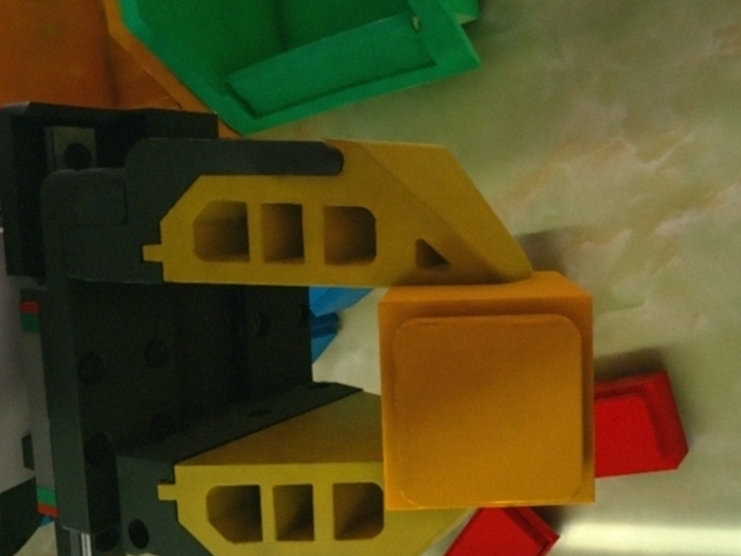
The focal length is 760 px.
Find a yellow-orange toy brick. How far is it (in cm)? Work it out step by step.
Pixel: (490, 407)
Opposite edges: (484, 284), (491, 506)
Apparent span = sqrt((491 - 484)^2 + (506 - 284)^2) = 222 px
Physical span: about 3.4 cm
Distance = focal length * physical span / apparent span = 760 * 3.4 / 222 = 11.6 cm
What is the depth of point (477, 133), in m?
0.310
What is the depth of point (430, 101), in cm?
31.9
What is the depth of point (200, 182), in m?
0.133
